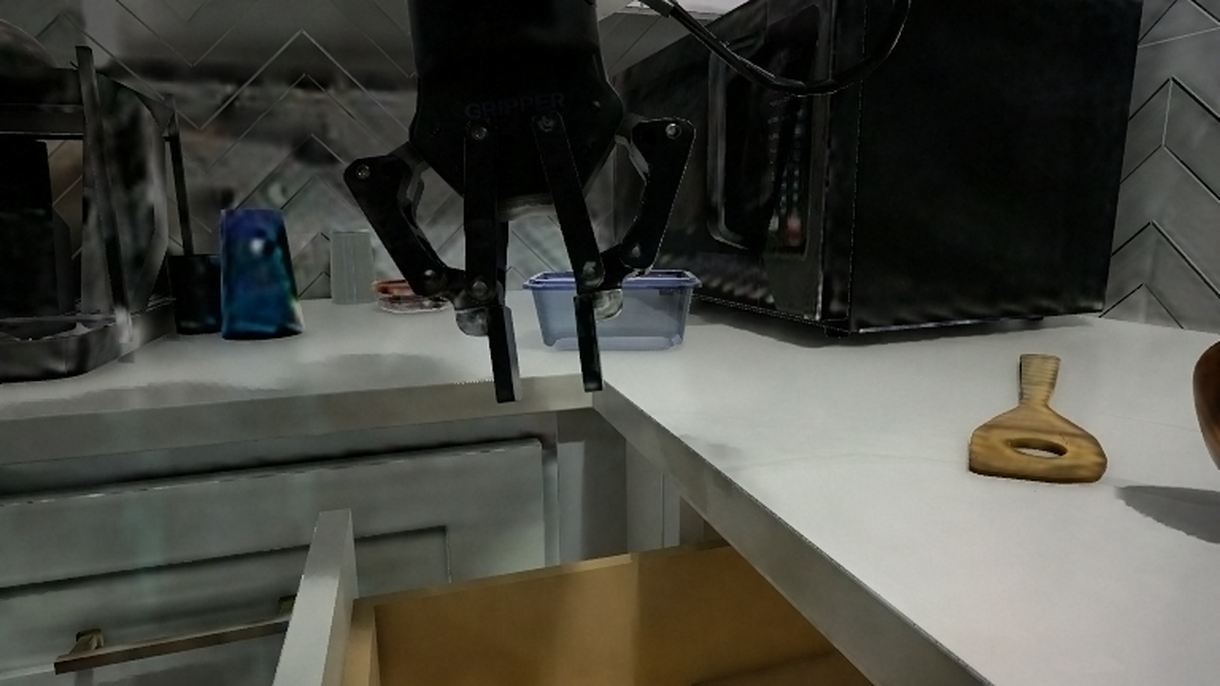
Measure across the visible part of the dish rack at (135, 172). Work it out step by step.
Real span ~ 24.6 cm
Edge pixels: (96, 73), (96, 368)
Apparent span = 368 - 73 = 295 px
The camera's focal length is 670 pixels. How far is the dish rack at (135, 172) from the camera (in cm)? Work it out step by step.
Depth = focal length * real span / apparent span = 670 * 24.6 / 295 = 55.9 cm
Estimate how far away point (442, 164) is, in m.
0.257
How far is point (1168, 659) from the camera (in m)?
0.186
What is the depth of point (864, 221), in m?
0.602
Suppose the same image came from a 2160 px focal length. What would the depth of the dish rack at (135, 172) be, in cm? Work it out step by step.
Depth = focal length * real span / apparent span = 2160 * 24.6 / 295 = 180.1 cm
